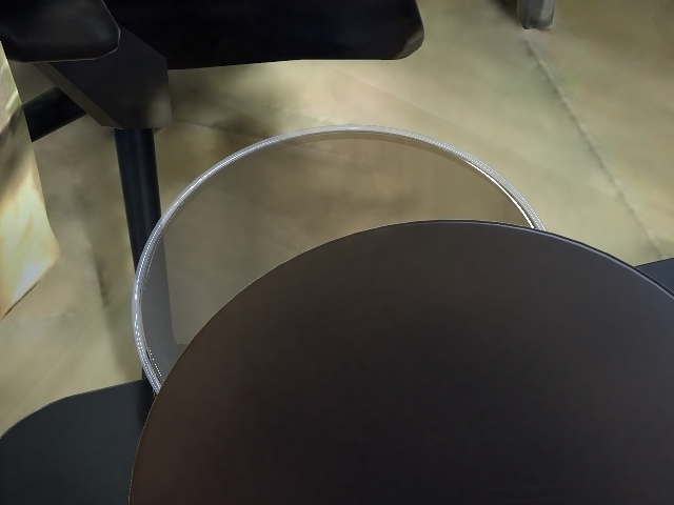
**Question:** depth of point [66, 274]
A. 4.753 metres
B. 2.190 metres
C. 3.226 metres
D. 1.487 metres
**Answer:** D

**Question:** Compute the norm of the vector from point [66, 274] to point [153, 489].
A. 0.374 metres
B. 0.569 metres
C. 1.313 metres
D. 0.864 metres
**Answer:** C

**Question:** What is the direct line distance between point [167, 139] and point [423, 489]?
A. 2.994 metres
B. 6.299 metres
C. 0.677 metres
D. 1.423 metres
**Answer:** D

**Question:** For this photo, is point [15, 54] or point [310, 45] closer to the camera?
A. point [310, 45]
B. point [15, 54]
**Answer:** B

